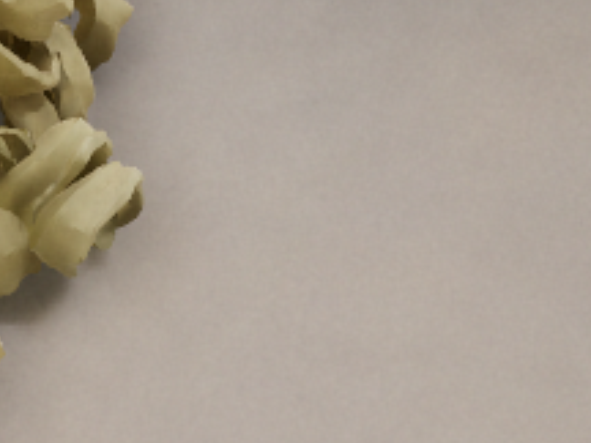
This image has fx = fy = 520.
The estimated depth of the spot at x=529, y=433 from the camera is 4.2 cm.
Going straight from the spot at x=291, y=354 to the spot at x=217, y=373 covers 0.7 cm.
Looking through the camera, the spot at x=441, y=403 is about 4.5 cm away.
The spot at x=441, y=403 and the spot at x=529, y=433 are 0.5 cm apart.
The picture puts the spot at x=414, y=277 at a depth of 5.6 cm.
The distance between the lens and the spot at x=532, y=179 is 6.3 cm.
